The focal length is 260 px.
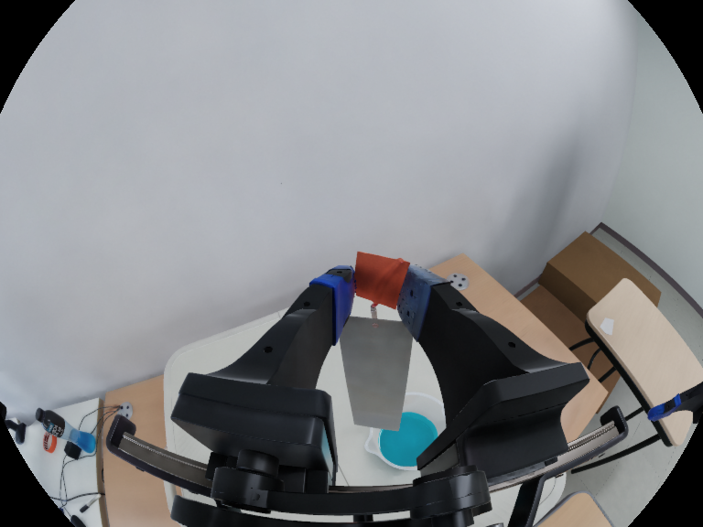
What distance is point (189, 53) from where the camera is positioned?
0.286 m

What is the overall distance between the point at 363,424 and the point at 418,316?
180 mm

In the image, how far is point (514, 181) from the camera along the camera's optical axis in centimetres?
85.3

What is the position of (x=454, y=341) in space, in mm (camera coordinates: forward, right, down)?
(77, 33, 25)

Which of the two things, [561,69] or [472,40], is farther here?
[561,69]

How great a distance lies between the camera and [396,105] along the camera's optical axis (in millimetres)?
512

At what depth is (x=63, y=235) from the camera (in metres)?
0.318

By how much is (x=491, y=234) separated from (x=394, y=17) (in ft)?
2.842

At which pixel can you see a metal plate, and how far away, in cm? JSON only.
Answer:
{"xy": [386, 365], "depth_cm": 15.8}

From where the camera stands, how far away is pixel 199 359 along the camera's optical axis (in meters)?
0.420

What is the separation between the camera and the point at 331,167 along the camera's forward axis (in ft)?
1.781

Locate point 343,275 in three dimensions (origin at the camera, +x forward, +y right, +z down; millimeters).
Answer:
(96, -3, 4)

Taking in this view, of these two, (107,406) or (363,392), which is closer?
(363,392)

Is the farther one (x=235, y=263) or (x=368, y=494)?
(x=235, y=263)

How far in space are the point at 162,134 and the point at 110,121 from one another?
0.116 meters

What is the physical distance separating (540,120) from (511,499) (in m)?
1.136

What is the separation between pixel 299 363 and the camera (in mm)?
66

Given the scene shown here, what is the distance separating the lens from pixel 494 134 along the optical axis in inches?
26.58
